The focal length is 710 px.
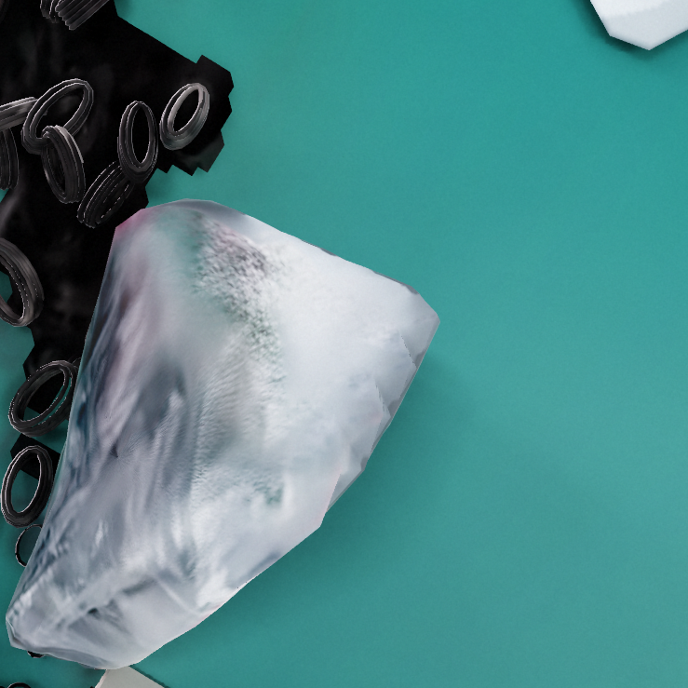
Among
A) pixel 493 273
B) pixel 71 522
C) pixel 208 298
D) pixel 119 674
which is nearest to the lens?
pixel 208 298

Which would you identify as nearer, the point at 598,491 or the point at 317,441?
the point at 317,441

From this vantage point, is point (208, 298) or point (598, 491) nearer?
point (208, 298)

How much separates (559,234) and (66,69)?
37.0 centimetres

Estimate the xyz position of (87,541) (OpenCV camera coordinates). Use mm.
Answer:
(-147, 114, 401)

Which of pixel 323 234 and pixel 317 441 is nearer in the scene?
pixel 317 441

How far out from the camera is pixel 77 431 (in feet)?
1.361

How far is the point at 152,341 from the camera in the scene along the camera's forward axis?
378 millimetres

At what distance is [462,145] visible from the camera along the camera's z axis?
53.7cm

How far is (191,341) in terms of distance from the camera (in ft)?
1.216

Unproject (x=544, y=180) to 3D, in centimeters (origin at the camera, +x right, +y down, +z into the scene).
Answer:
(14.9, -12.2, 54.2)

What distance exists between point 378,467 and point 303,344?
18.8 cm

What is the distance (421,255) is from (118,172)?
220 mm

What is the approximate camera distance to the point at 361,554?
50.9cm

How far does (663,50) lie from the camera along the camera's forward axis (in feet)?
1.833

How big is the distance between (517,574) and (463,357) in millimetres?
164

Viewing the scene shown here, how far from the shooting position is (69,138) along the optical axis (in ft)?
1.511

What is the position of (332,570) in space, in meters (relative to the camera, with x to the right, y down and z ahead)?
(-0.008, 0.163, 0.506)

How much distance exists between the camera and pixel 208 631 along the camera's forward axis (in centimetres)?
49.4

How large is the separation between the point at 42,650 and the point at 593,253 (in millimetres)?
472

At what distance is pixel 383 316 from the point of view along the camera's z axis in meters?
0.360

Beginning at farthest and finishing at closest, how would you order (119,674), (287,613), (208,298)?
(287,613) → (119,674) → (208,298)

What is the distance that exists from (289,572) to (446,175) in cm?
31.1
